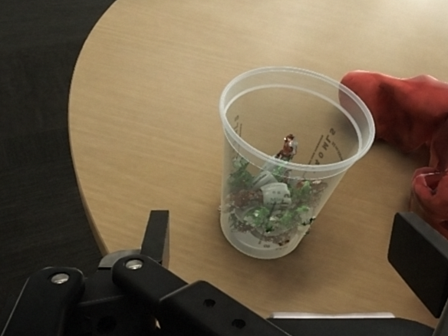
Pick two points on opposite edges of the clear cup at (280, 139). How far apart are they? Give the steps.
Real span ≈ 12.5 cm
Edges: (220, 221), (328, 76)
Span in the image = √((328 - 220)² + (221 - 76)²) = 181 px
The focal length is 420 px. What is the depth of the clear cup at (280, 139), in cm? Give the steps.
Distance = focal length · real span / span in the image = 420 · 12.5 / 181 = 29.0 cm
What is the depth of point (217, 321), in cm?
8.5
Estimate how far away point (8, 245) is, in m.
1.11
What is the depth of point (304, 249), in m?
0.32
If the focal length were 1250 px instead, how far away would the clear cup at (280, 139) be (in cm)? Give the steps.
Distance = focal length · real span / span in the image = 1250 · 12.5 / 181 = 86.3 cm
